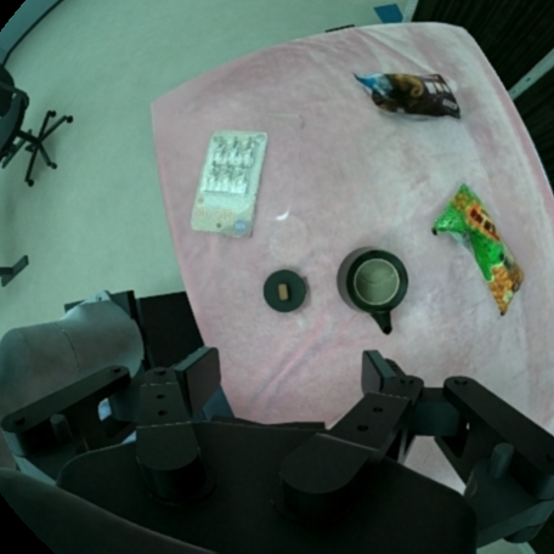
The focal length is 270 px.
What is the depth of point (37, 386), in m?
0.16
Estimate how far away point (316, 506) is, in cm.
2.8
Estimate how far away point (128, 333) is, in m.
0.35
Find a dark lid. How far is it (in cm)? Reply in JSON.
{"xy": [281, 293], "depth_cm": 36.3}
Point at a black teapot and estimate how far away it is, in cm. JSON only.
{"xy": [368, 267], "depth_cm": 38.1}
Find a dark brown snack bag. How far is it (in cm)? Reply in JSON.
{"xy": [385, 86], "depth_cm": 35.4}
